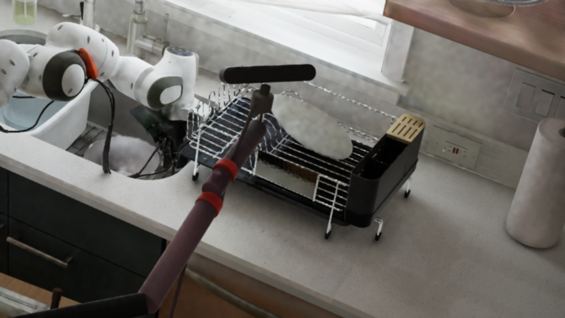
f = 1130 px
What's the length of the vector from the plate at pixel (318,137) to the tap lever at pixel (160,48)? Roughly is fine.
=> Roughly 0.6 m
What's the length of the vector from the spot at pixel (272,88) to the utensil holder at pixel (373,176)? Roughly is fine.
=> Roughly 0.6 m
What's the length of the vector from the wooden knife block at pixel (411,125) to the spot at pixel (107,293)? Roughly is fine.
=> Roughly 0.8 m
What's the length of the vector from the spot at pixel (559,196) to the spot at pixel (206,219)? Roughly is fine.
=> Roughly 1.0 m
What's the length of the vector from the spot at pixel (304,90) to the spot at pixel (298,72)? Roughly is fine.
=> Roughly 0.9 m
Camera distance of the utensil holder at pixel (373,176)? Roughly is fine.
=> Roughly 2.5 m
